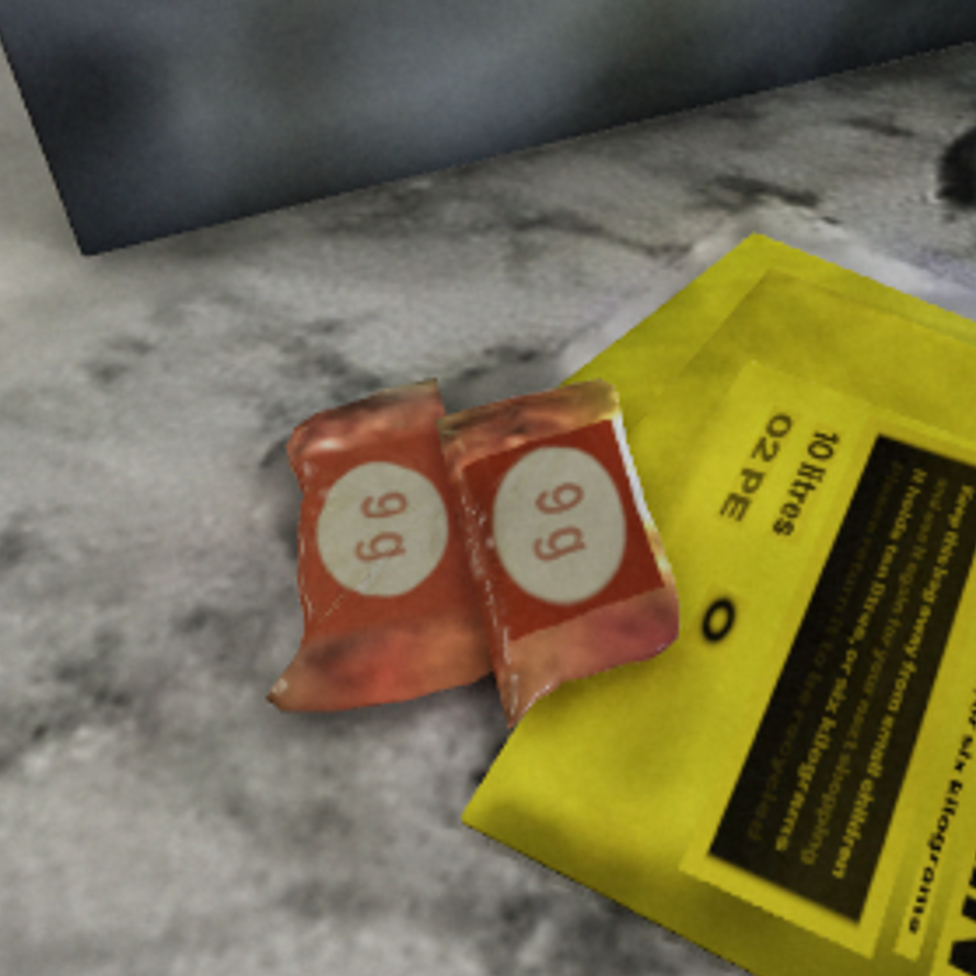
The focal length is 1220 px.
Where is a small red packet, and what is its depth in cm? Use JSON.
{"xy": [561, 585], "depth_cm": 22.4}
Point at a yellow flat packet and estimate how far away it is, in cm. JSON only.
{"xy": [932, 841], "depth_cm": 20.0}
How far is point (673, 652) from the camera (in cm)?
22.3
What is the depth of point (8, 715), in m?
0.218
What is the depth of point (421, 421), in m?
0.254
